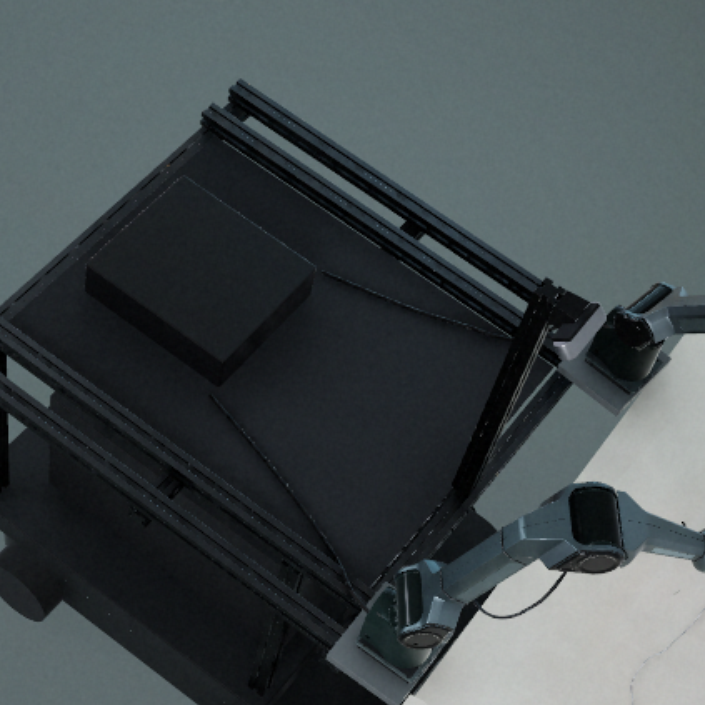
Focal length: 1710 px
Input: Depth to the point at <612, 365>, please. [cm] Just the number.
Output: 256
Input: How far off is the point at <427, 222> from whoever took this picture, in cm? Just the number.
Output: 272
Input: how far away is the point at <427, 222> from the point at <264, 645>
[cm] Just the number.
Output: 71
